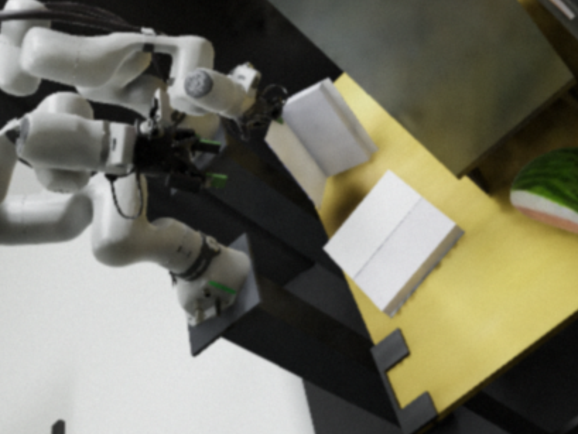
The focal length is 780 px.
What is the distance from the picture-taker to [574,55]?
1.81 metres

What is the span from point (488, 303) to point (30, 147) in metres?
0.95

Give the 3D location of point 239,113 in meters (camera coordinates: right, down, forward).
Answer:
(-0.118, -0.248, 1.921)

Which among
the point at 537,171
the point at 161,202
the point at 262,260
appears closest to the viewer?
the point at 537,171

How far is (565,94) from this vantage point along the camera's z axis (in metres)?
1.68

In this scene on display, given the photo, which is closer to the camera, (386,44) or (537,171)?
(386,44)

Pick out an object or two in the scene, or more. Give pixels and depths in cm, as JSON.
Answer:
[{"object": "open book", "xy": [373, 239], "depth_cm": 192.7}]

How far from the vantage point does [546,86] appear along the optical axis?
1604 mm

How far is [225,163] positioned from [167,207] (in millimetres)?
640

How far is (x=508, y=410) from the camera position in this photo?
1.85 m

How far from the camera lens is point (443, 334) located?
5.516 feet

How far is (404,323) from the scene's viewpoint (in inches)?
69.83

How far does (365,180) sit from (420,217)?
299 mm

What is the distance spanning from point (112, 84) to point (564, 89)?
3.894 ft

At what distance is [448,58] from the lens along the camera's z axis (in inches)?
59.38

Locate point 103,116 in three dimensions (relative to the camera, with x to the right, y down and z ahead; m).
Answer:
(-0.607, -0.326, 2.636)

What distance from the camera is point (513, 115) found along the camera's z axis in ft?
5.35

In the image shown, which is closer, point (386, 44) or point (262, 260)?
point (386, 44)
